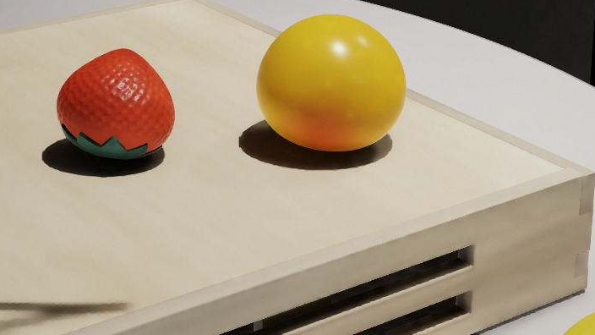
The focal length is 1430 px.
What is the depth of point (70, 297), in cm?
46.6
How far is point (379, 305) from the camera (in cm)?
51.1
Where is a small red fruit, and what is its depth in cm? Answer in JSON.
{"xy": [115, 86], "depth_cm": 55.2}
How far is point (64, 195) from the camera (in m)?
0.540
